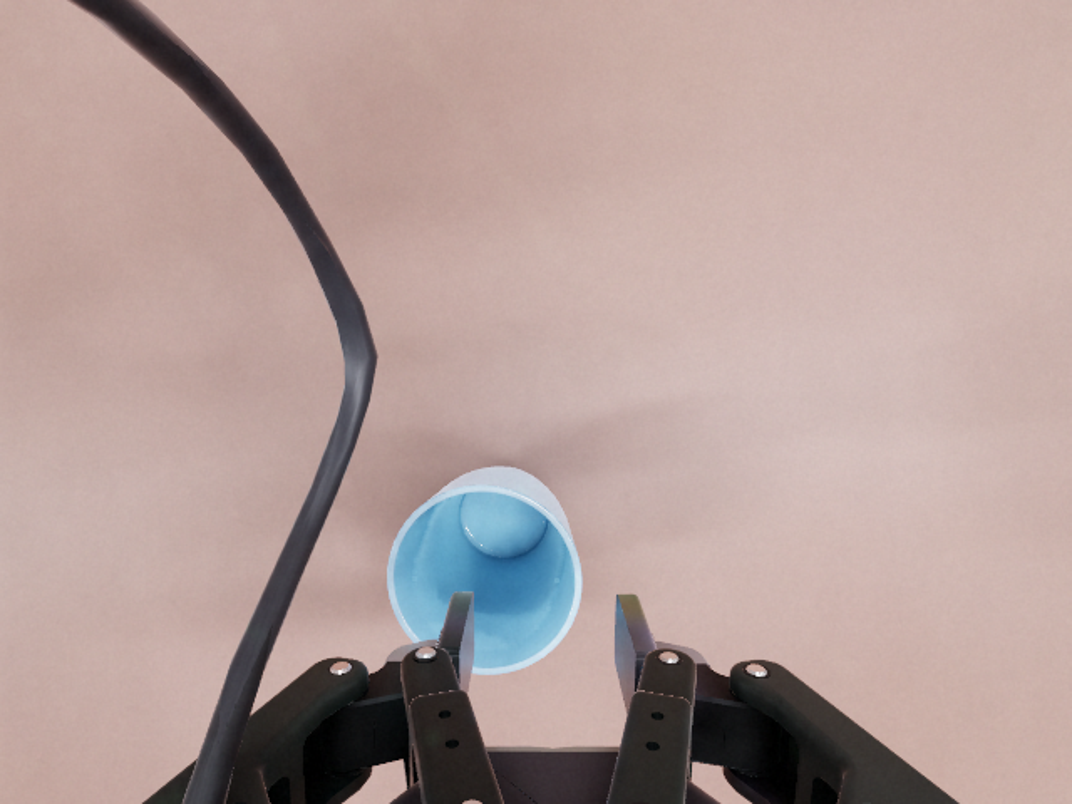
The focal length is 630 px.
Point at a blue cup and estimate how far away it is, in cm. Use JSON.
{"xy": [523, 602], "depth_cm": 31.0}
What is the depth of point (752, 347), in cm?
34.8
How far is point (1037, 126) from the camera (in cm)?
33.5
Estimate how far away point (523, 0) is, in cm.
33.7
